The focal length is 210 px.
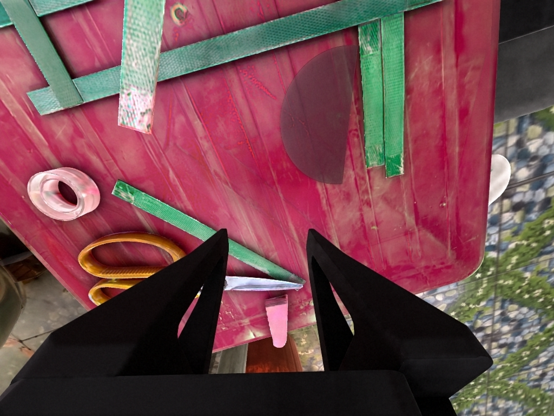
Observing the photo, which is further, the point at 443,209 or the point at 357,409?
the point at 443,209

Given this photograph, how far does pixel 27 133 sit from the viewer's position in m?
0.16

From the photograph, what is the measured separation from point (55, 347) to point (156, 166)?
0.16 meters

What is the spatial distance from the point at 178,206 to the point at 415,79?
217 millimetres

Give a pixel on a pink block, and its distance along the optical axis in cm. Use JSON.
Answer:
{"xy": [274, 318], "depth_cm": 23.3}

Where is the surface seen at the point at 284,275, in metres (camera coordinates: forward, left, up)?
(0.220, -0.008, -0.070)

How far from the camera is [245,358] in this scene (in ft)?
2.24

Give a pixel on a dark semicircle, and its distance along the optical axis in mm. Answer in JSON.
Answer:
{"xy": [315, 129], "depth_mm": 168}

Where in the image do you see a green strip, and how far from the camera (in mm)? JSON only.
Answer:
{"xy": [138, 88], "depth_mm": 96}

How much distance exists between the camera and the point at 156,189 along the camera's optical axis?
182mm

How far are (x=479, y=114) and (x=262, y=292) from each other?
0.25 m

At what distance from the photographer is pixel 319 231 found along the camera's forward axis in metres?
0.20

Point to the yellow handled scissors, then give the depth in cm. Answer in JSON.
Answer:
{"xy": [85, 258], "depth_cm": 19.3}

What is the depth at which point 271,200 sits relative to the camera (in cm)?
19.1

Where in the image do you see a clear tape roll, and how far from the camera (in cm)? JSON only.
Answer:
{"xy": [47, 200], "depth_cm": 16.7}

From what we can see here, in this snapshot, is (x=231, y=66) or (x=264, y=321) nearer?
(x=231, y=66)

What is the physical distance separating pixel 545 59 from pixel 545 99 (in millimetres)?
78

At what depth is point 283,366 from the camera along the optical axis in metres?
0.75

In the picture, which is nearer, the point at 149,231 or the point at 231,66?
the point at 231,66

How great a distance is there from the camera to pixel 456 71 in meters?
0.16

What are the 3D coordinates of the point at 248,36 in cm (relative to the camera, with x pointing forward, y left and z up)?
(14.2, 1.9, 11.4)

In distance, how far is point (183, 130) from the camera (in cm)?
16.6
